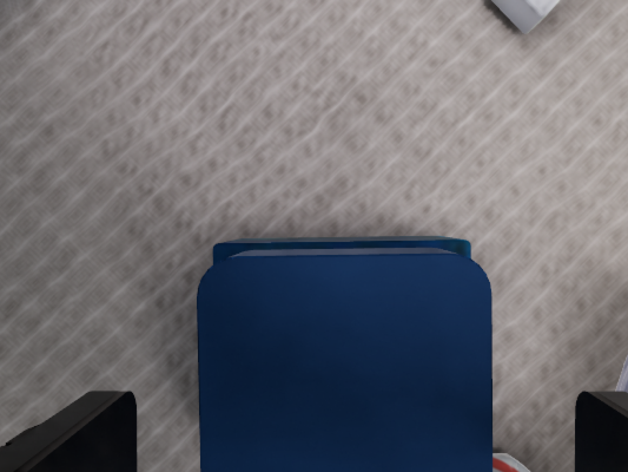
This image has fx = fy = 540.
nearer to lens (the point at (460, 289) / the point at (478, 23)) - the point at (460, 289)
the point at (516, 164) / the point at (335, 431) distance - 102 mm
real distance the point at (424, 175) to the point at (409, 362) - 74 mm
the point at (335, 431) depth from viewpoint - 112 mm
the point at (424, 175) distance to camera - 168 mm
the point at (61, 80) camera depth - 170 mm
